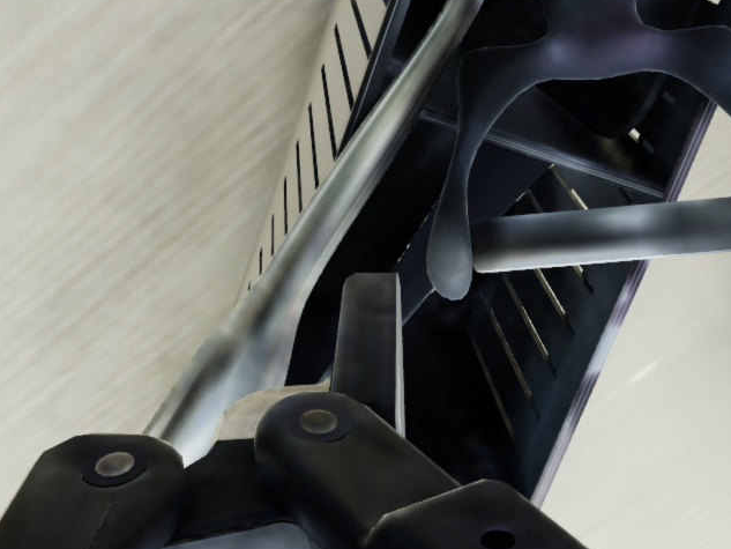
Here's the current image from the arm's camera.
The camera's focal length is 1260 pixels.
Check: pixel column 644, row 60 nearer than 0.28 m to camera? Yes
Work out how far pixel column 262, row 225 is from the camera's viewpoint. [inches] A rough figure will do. 13
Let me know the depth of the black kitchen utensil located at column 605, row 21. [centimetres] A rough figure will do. 22
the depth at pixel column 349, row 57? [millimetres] 259
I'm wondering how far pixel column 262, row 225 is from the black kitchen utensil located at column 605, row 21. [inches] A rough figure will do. 5
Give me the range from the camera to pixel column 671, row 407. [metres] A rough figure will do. 0.38
